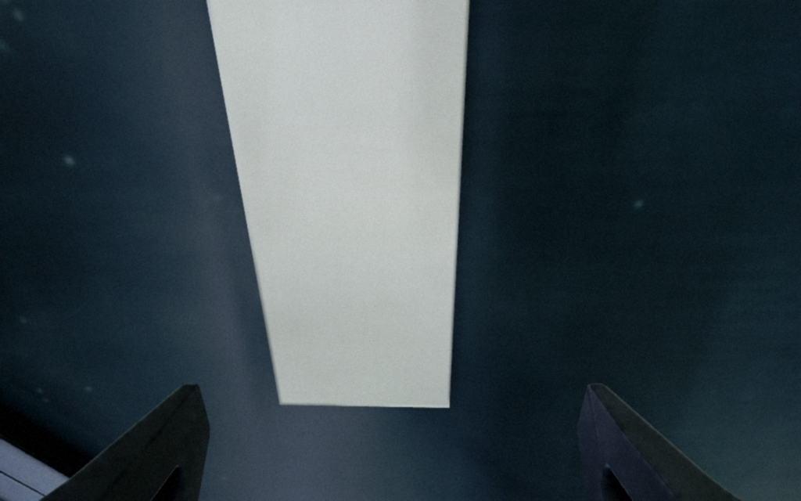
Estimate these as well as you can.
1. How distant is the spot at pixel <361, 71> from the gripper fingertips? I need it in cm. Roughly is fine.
Around 7cm.
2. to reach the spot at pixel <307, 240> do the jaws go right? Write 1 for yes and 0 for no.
0
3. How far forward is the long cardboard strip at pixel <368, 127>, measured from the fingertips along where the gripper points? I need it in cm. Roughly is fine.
Around 4cm.
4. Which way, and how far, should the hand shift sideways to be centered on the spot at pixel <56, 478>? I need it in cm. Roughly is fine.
Left 11cm.
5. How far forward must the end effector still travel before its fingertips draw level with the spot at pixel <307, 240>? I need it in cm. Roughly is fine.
Around 4cm.
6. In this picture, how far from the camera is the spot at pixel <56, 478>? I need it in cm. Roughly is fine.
Around 19cm.
